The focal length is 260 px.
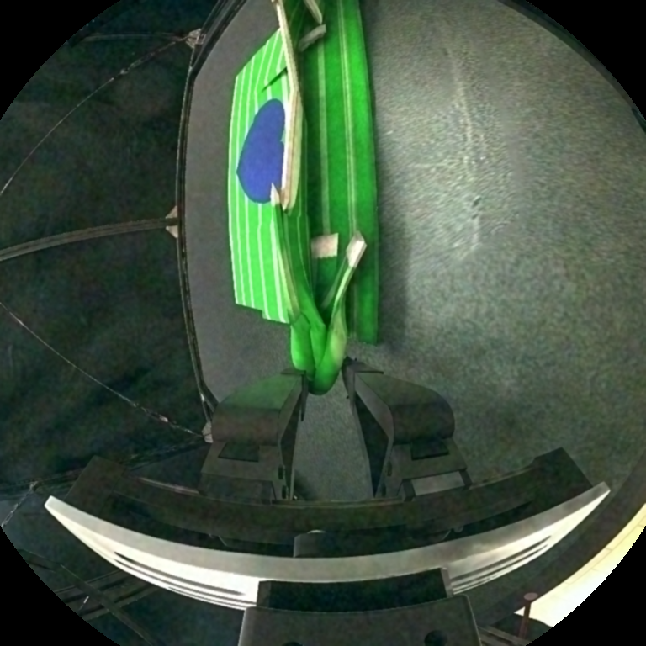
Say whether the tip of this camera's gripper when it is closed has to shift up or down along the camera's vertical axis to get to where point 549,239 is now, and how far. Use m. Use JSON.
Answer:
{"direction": "up", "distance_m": 0.058}

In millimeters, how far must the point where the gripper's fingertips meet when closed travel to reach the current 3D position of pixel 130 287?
578

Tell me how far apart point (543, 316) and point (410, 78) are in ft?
0.48

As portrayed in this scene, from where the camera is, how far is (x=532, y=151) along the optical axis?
7.0 cm

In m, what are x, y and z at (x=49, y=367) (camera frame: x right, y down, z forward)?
(-0.646, 0.104, 0.371)

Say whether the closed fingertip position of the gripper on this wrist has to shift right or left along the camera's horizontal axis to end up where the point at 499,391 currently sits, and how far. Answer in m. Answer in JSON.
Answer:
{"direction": "right", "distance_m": 0.086}

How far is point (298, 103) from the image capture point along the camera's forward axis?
118 mm

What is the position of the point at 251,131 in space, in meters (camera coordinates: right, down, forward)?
(-0.074, -0.198, 0.215)

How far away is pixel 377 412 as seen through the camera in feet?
0.27

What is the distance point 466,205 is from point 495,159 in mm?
28

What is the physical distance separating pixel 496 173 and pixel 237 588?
15.8 centimetres

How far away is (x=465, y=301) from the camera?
115mm

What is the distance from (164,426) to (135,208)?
22.53 inches

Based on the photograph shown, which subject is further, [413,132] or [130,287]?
[130,287]

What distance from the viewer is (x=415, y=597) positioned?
19 mm

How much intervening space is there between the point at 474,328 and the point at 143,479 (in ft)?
0.47

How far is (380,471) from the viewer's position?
9.1cm

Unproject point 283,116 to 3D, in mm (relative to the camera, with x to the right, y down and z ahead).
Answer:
(-34, -175, 173)

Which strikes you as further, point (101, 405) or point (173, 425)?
point (173, 425)

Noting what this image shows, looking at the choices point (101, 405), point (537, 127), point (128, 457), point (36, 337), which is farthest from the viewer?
point (128, 457)

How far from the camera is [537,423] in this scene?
9.1 centimetres

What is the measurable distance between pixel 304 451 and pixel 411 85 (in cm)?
34.1

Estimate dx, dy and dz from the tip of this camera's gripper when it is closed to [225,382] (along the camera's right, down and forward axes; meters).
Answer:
(-0.185, 0.089, 0.321)

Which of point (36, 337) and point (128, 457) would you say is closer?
point (36, 337)

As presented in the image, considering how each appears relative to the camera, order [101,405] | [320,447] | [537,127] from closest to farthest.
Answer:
[537,127] < [320,447] < [101,405]

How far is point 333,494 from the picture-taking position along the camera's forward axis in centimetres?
25.0

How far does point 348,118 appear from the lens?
133mm
